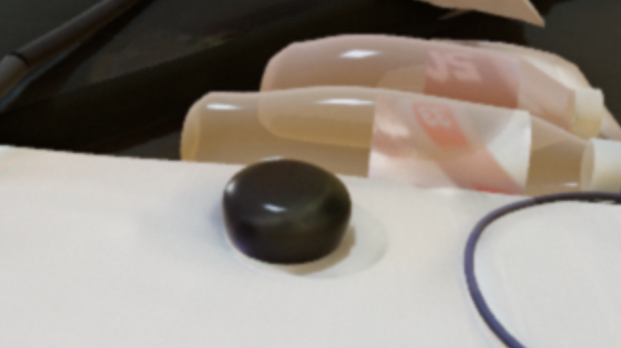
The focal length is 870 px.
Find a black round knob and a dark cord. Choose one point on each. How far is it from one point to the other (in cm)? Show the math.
Black round knob: at (283, 199), depth ≈ 33.0 cm
Dark cord: at (25, 58), depth ≈ 39.1 cm
Difference in the image plane ≈ 13.9 cm
Depth difference = 39.1 − 33.0 = 6.1 cm
Straight-line distance = √(difference in the image plane² + depth difference²) = √(13.9² + 6.1²) = 15.2 cm
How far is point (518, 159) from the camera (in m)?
0.395
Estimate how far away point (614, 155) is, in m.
0.407
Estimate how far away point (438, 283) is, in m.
0.330
